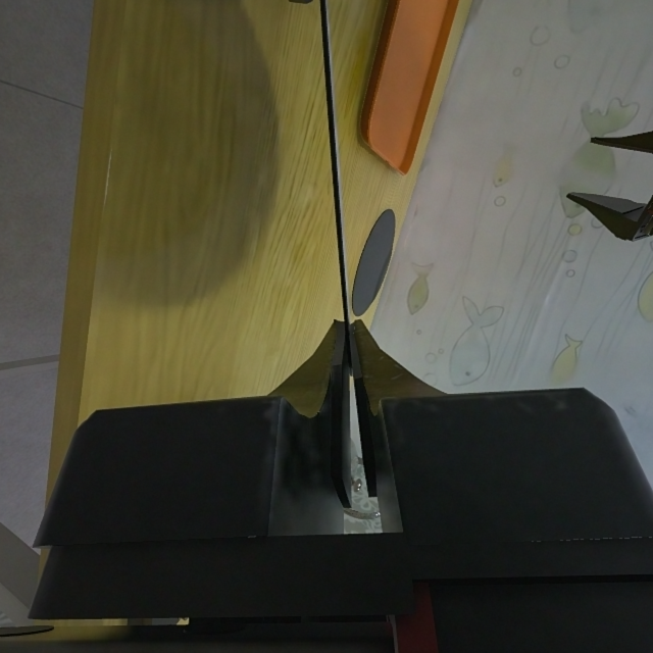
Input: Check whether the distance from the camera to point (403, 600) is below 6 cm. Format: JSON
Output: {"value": true}
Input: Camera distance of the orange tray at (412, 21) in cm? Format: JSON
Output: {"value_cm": 39.8}
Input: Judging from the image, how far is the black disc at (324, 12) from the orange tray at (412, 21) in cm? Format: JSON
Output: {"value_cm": 40.9}
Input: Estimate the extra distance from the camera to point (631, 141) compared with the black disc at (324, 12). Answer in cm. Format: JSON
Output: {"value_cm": 26.5}
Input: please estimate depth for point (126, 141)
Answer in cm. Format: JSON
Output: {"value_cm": 16.0}
